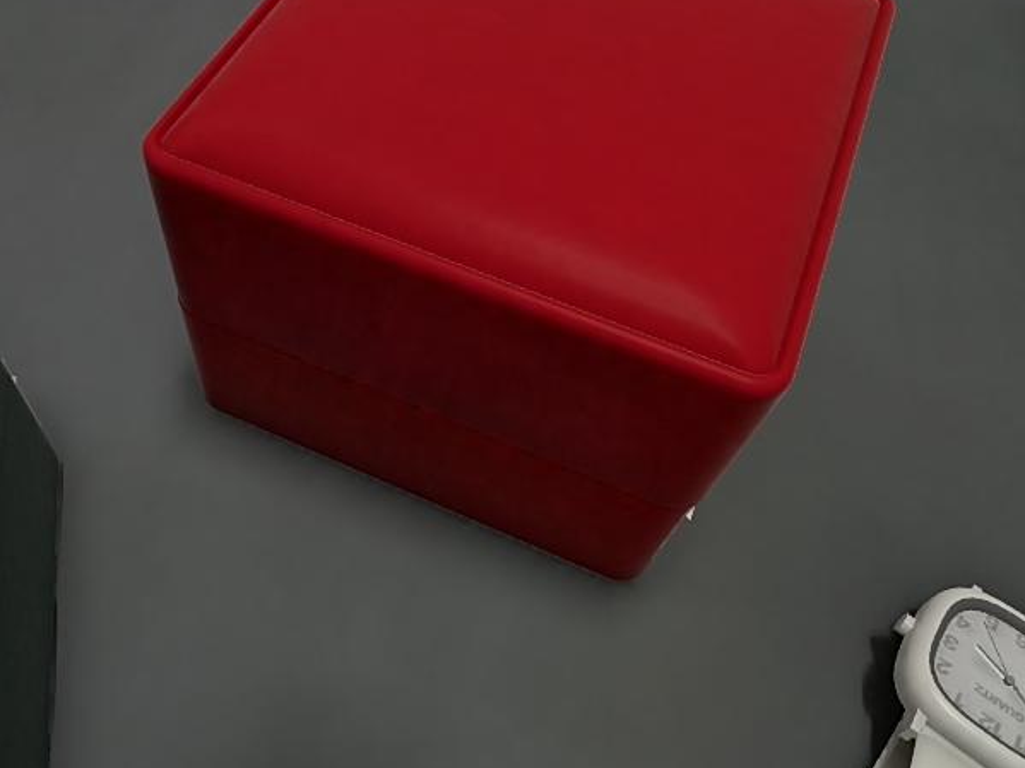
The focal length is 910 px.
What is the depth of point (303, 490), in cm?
19.4
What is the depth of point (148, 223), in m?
0.23
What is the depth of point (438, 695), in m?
0.17
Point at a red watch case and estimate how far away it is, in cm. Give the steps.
Position in the image: (591, 180)
Edges: (164, 112), (814, 302)
Apparent size = sqrt((814 - 164)^2 + (302 - 112)^2) = 677 px
Physical size: about 10.2 cm
Distance from the camera = focal length * physical size / apparent size = 910 * 10.2 / 677 = 13.7 cm
